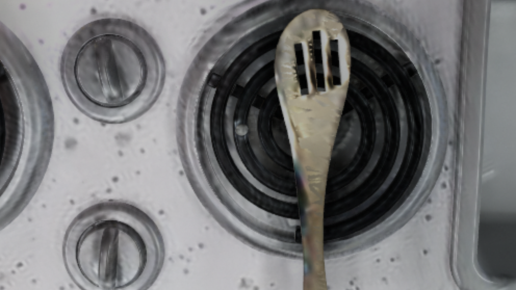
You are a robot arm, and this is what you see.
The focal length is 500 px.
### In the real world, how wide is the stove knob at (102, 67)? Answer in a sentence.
A grasp on the stove knob at (102, 67) requires a jaw opening of about 3.5 cm.

